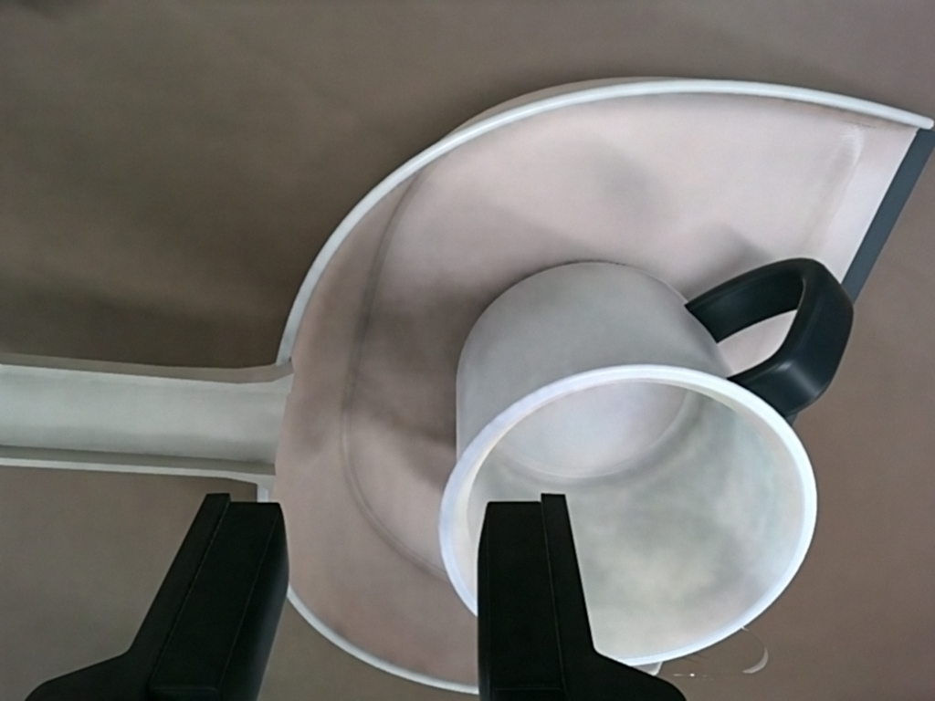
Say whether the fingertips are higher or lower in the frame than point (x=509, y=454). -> lower
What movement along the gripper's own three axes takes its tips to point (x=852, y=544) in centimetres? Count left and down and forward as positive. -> -16.7, +10.3, +11.6
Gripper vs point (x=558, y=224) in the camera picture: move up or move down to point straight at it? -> up
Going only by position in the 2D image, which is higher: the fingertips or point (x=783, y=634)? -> the fingertips
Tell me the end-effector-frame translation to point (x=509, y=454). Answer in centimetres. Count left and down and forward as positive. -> -3.1, +5.6, +11.0
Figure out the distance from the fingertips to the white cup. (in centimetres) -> 14.4
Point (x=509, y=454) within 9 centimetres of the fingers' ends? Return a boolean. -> false
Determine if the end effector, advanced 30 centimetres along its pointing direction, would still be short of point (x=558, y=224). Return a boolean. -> false
